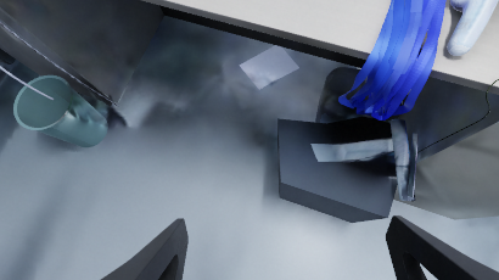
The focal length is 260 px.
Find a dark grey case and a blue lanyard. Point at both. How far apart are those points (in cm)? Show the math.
Dark grey case: pixel (335, 168), depth: about 75.3 cm
Blue lanyard: pixel (432, 9), depth: about 39.8 cm
Difference across the image: about 25.1 cm
Depth difference = 75.3 - 39.8 = 35.5 cm
Total distance = sqrt(difference across the image^2 + depth difference^2) = sqrt(25.1^2 + 35.5^2) = 43.5 cm
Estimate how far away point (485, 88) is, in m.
0.382
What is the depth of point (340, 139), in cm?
77.6
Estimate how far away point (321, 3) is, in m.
0.424
